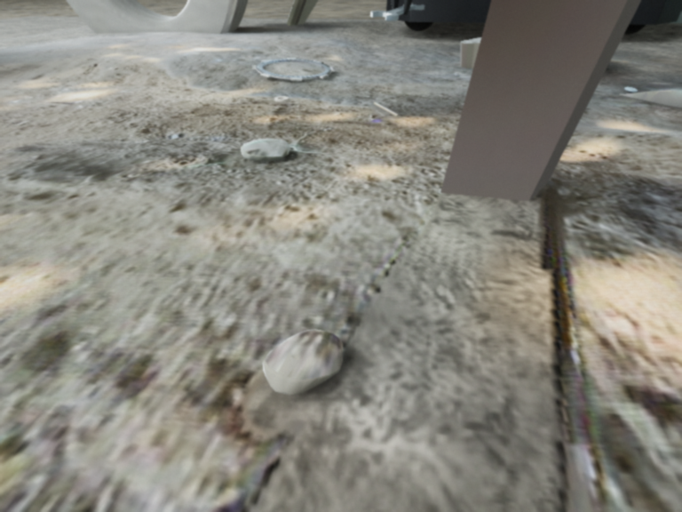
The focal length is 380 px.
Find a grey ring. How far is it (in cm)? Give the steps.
Position in the image: (269, 75)
Edges: (255, 69), (334, 69)
Size in the image = 334 - 255 = 79 px
Real size ≈ 12.0 cm
Distance from the camera = focal length * real size / size in the image = 380 * 12.0 / 79 = 57.7 cm
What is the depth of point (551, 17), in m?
0.18
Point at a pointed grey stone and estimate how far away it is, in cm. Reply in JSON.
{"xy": [667, 97], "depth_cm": 44.6}
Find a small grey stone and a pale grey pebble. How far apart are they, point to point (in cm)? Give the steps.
Small grey stone: at (271, 145), depth ≈ 31.0 cm
Pale grey pebble: at (324, 353), depth ≈ 13.8 cm
Gap across the image ≈ 13.6 cm
Depth gap = 31.0 - 13.8 = 17.2 cm
Straight-line distance = sqrt(gap across the image^2 + depth gap^2) = sqrt(13.6^2 + 17.2^2) = 21.9 cm
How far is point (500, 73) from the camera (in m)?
0.20
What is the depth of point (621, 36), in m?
0.20
